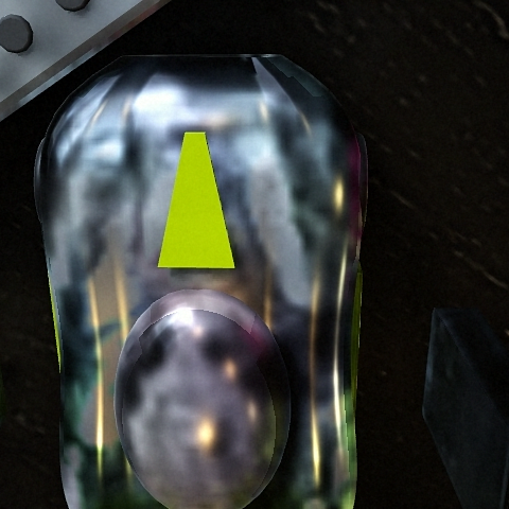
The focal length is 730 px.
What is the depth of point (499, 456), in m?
0.089
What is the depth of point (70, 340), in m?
0.120
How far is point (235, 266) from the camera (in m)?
0.115
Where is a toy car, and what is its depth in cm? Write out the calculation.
Pixel: (258, 181)
Opposite edges: (48, 281), (362, 281)
Apparent size = 362 - 48 = 314 px
Actual size ≈ 5.0 cm
Depth = focal length · actual size / apparent size = 730 · 5.0 / 314 = 11.6 cm
